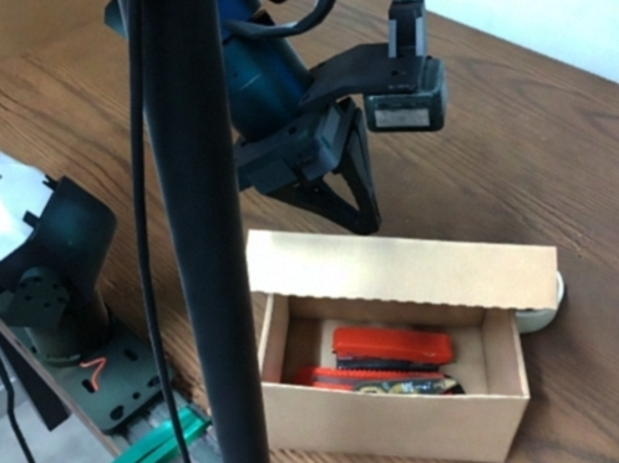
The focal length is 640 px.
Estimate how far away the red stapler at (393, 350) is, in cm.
54.4
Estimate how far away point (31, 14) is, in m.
0.965
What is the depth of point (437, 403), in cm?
44.8
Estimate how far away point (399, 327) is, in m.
0.603
